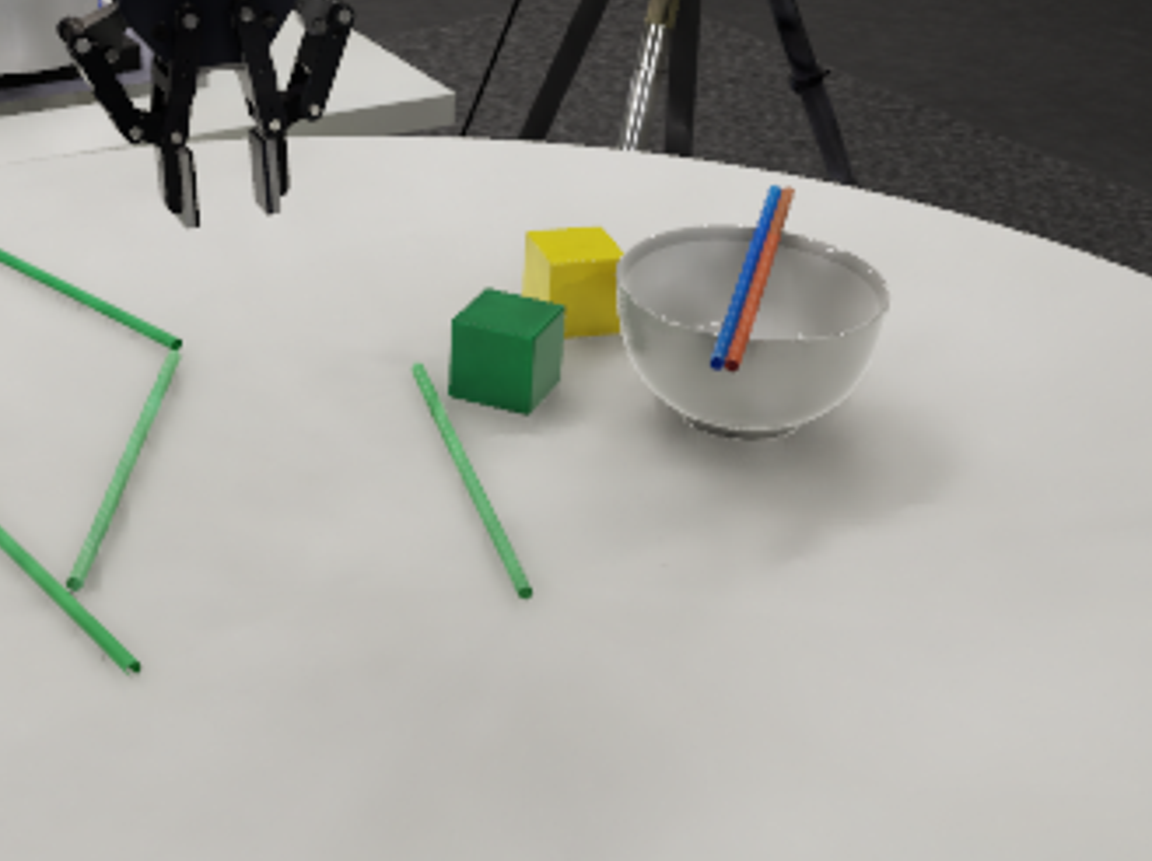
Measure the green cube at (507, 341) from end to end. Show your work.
Physical size ≈ 6.6 cm
Endpoints: (493, 405), (519, 294)
Apparent size = sqrt((519 - 493)^2 + (405 - 294)^2) = 114 px
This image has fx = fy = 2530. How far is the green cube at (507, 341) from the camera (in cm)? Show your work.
Depth = focal length * physical size / apparent size = 2530 * 6.6 / 114 = 146.5 cm
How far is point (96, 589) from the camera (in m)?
1.21
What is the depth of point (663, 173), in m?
1.75
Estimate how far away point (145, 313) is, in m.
1.47
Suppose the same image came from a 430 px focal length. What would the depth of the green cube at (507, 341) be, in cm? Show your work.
Depth = focal length * physical size / apparent size = 430 * 6.6 / 114 = 24.9 cm
